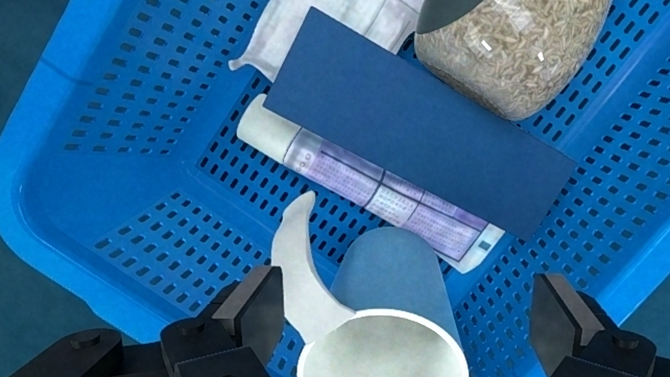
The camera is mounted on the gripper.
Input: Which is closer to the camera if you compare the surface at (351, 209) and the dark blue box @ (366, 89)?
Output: the dark blue box @ (366, 89)
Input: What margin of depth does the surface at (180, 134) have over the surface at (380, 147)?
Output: 45 mm
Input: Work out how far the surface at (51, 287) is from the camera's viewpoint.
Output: 375 mm
